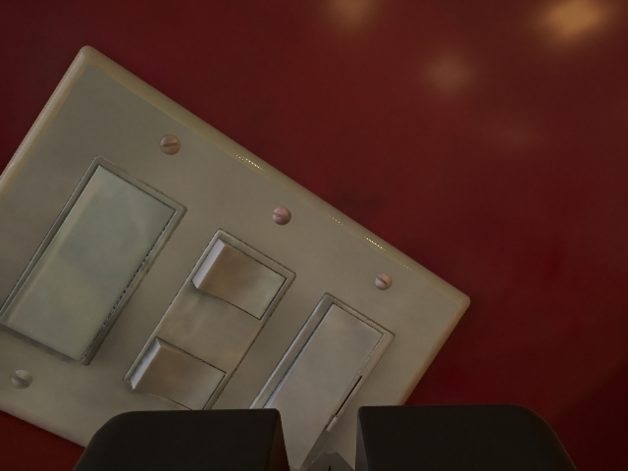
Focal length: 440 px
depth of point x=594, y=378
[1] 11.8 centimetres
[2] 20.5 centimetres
[2] 20.5 centimetres
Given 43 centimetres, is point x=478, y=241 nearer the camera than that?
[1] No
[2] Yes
[2] Yes
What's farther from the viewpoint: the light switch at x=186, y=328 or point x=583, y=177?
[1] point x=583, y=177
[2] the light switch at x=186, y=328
[1] point x=583, y=177
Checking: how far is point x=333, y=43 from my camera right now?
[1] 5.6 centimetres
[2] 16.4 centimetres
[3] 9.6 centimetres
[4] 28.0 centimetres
[2] 16.4 centimetres
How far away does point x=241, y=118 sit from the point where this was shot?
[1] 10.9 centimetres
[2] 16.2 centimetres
[2] 16.2 centimetres
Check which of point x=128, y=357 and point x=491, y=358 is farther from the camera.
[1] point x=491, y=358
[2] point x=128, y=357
[1] point x=491, y=358
